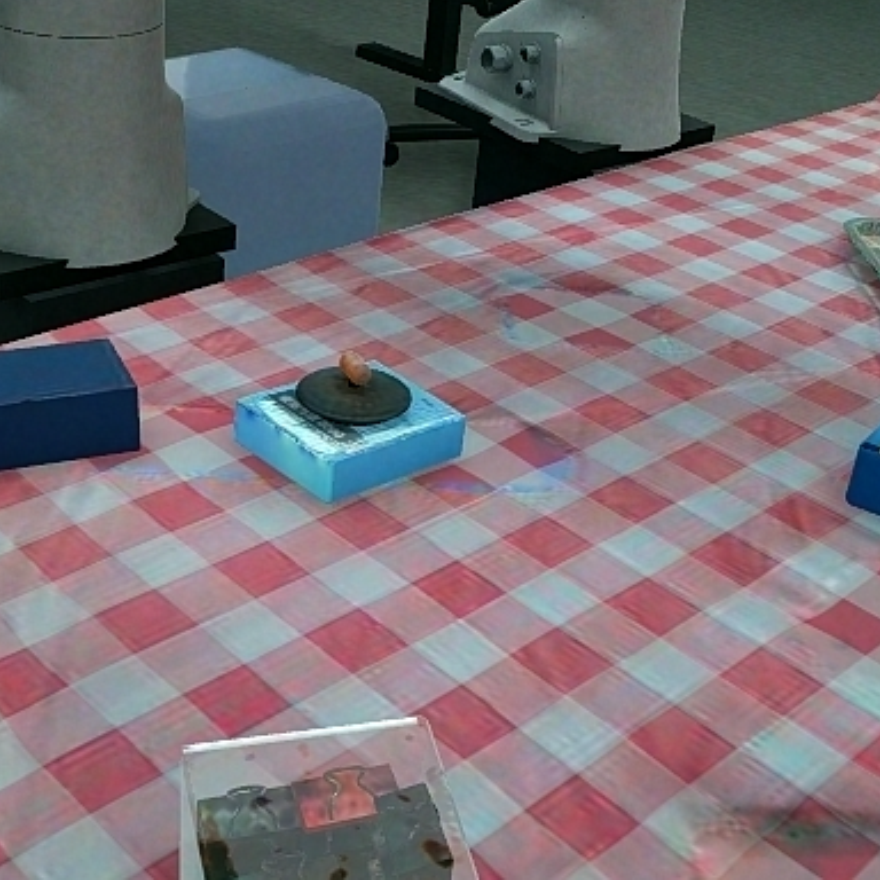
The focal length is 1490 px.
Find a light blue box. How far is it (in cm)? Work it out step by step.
Position in the image: (393, 448)
Edge pixels: (259, 458), (446, 404)
Apparent size = sqrt((446 - 259)^2 + (458 - 404)^2) = 195 px
True size: about 10.0 cm
Depth = focal length * true size / apparent size = 1490 * 10.0 / 195 = 76.4 cm
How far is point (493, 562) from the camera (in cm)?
68.0
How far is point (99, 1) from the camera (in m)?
0.866
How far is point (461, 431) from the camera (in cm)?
75.6
